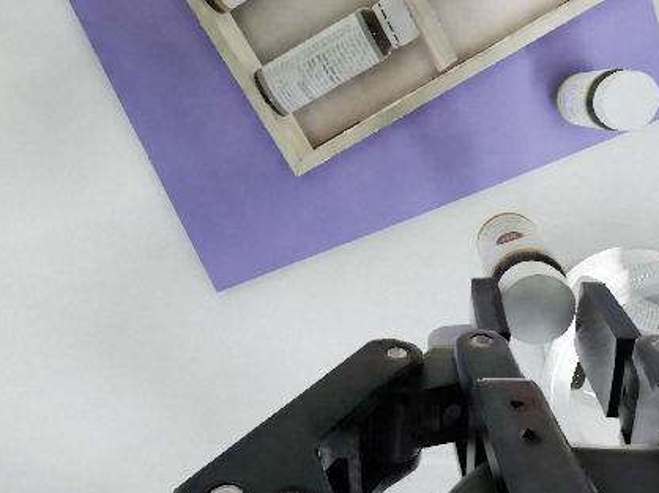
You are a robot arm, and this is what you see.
(1) The grey banded white vial @ x=292, y=70 right of the gripper?
Solution: No
(2) Going by the picture from the wrist, should the gripper shift up or shift down to point at the orange banded white vial @ x=513, y=230?
Solution: Up
(3) Say whether I should move up or down, in my camera's view, to point at the grey banded white vial @ x=292, y=70.
Solution: Up
(4) Estimate how much forward motion is left before the fingertips draw level with the orange banded white vial @ x=513, y=230. Spell it out.
Solution: Four centimetres
(5) How far ahead of the fingertips is the grey banded white vial @ x=292, y=70, measured along the gripper's pointing direction? Spell it out.
Solution: Twelve centimetres
